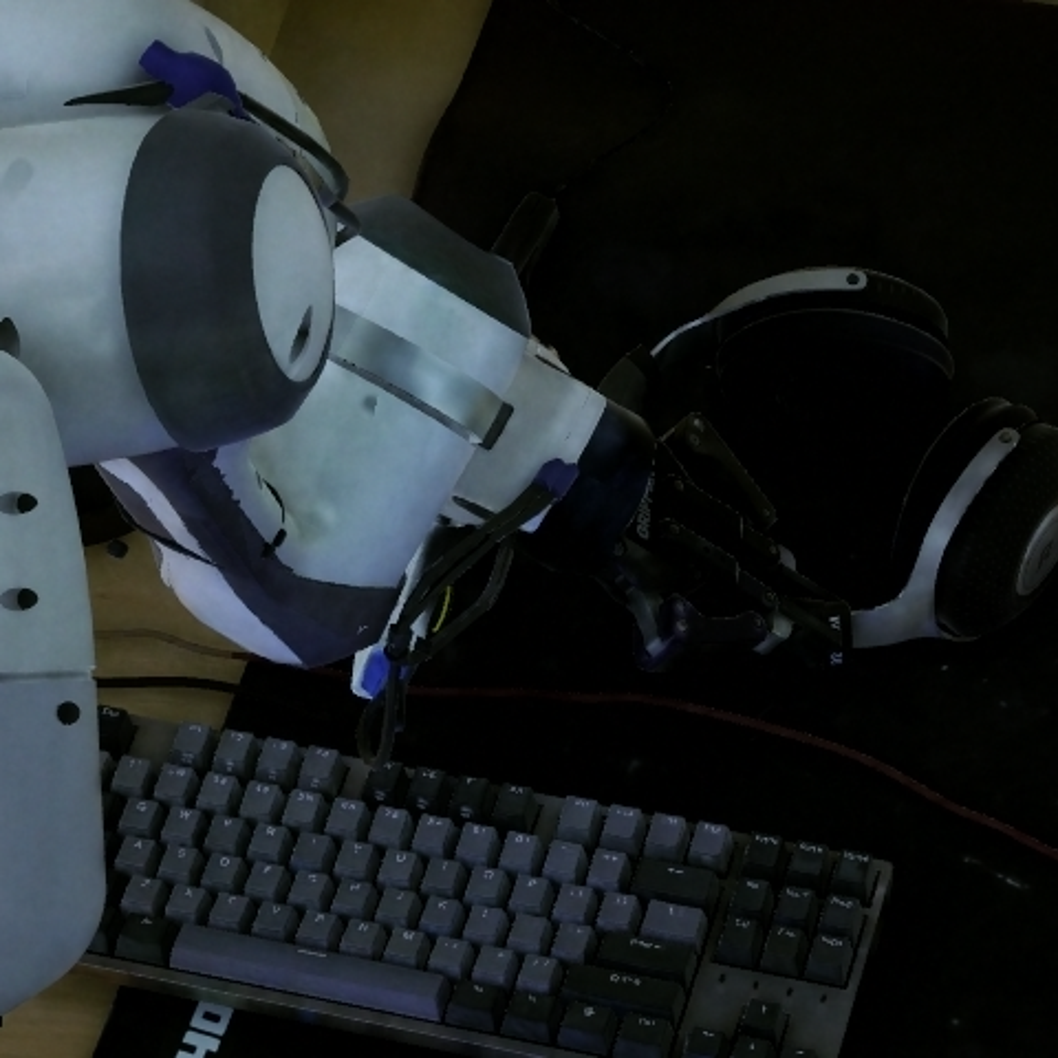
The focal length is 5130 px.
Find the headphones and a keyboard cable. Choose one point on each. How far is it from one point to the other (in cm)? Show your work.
Headphones: at (856, 325), depth: about 230.1 cm
Keyboard cable: at (241, 693), depth: about 226.0 cm
Offset across the image: about 31.7 cm
Depth offset = 230.1 - 226.0 = 4.1 cm
Total distance = sqrt(offset across the image^2 + depth offset^2) = sqrt(31.7^2 + 4.1^2) = 32.0 cm
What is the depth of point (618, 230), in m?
2.452
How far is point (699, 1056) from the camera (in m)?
2.086
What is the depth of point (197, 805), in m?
2.177
